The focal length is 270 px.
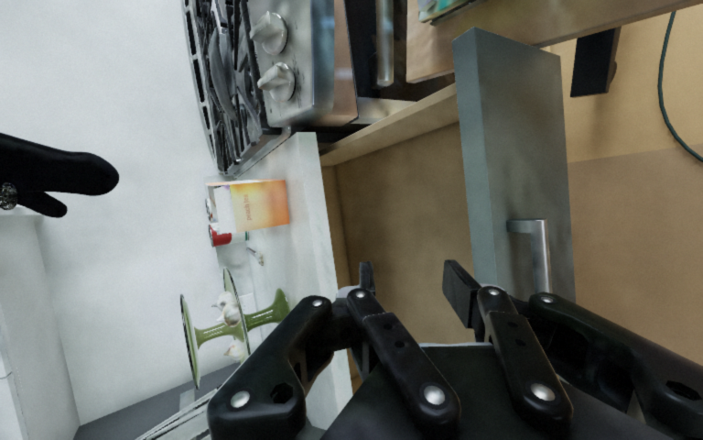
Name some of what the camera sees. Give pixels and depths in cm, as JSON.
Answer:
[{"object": "range knob", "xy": [274, 29], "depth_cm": 38.4}, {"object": "black oven mitt", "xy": [51, 172], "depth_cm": 53.1}, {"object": "small green glass cake stand", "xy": [190, 346], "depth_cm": 53.4}, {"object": "orange box", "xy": [272, 207], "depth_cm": 52.3}, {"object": "large green cake stand", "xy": [279, 305], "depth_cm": 66.9}]

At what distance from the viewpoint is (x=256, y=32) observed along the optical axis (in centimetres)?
38.8

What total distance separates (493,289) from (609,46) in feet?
2.918

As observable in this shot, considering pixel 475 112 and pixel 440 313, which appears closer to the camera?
pixel 475 112

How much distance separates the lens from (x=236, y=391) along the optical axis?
71 mm

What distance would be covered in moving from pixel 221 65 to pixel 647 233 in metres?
1.162

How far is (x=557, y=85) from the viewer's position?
304 mm

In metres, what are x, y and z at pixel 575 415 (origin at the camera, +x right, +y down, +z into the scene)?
(0.054, 0.047, 0.066)

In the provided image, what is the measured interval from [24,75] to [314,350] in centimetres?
114.3

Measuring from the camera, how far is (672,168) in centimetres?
70.0

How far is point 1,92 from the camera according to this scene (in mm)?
706

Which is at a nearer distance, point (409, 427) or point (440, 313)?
point (409, 427)

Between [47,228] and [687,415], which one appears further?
[47,228]

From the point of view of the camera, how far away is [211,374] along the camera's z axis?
94.1cm

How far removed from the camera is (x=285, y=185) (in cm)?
53.1

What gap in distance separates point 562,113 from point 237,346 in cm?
74.3

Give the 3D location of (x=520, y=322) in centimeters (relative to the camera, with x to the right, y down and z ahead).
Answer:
(5.6, 3.4, 9.0)

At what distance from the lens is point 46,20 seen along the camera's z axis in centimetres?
74.7
